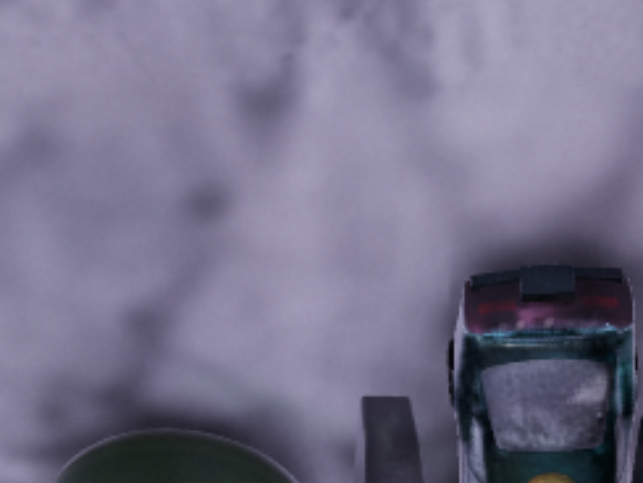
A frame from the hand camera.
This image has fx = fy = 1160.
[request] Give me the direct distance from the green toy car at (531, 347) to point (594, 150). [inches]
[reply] Approx. 1.1 inches.
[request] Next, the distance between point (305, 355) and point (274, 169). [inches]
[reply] Approx. 1.4 inches.
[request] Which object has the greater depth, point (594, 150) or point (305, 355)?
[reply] Point (305, 355).
